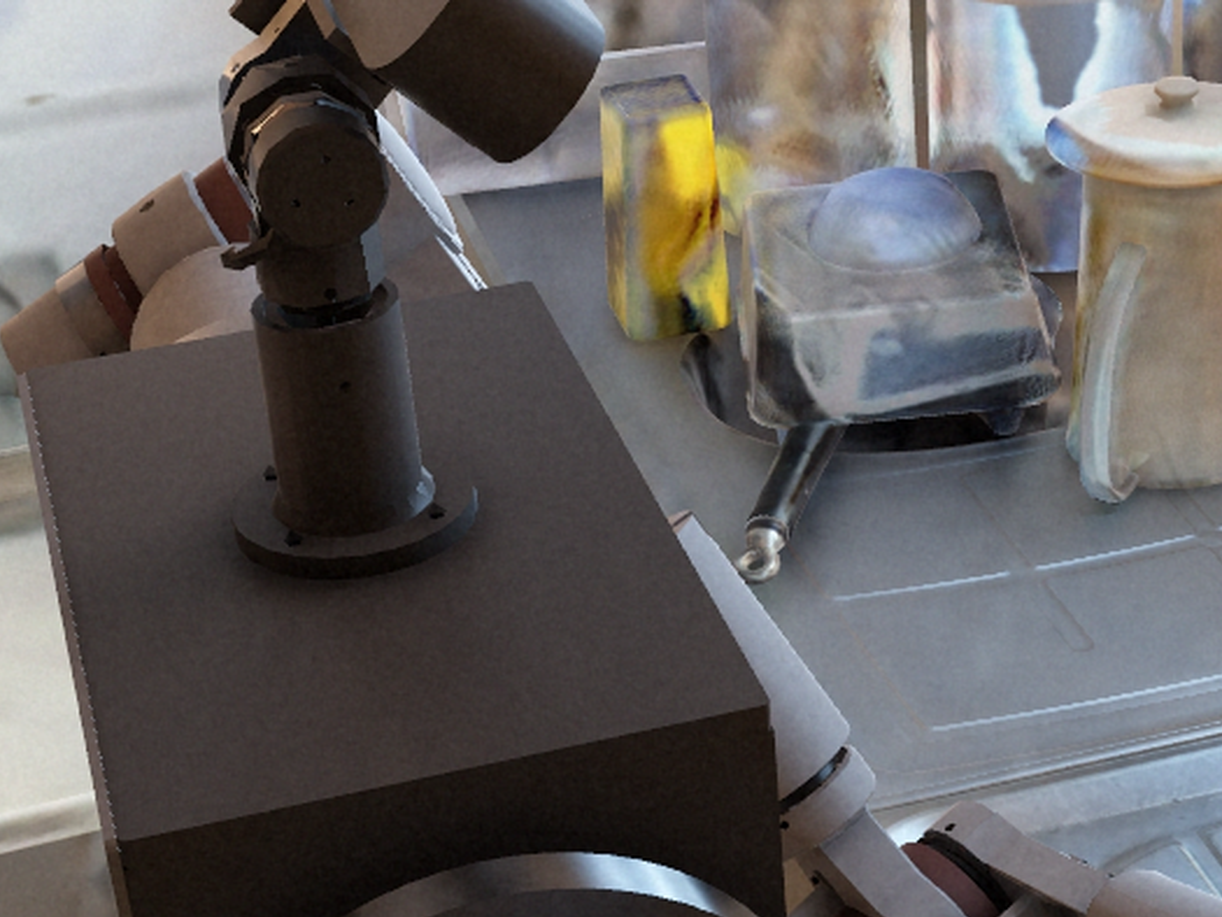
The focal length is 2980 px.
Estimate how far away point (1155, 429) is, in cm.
185.0
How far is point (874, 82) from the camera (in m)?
2.17
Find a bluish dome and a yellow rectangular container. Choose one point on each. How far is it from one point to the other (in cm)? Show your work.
Bluish dome: at (913, 229), depth ≈ 193.0 cm
Yellow rectangular container: at (683, 240), depth ≈ 206.4 cm
Difference across the image ≈ 15.2 cm
Depth difference = 206.4 - 193.0 = 13.4 cm
Distance = √(difference across the image² + depth difference²) = √(15.2² + 13.4²) = 20.3 cm
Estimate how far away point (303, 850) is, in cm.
72.0
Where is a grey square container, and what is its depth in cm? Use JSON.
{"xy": [834, 333], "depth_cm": 189.4}
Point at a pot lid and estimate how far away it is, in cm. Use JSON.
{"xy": [1162, 115], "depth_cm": 180.3}
